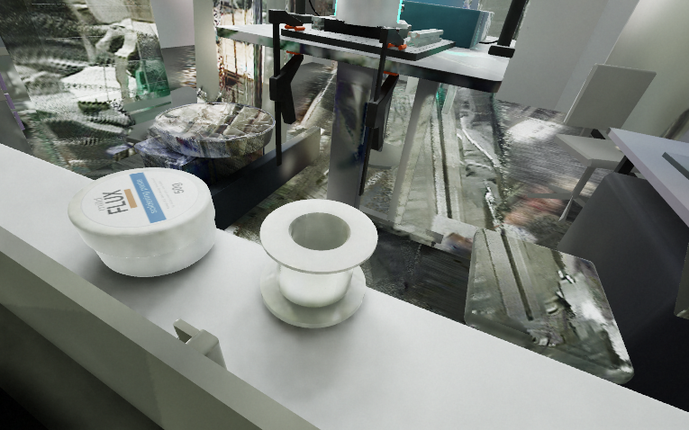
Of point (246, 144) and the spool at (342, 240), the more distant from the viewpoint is point (246, 144).
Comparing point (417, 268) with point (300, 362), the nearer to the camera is point (300, 362).
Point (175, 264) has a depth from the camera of 150 millimetres.
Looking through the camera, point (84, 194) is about 147 millimetres away.
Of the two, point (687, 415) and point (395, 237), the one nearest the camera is point (687, 415).
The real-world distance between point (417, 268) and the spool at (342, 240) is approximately 1613 millimetres.
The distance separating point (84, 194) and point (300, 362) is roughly 129 millimetres.
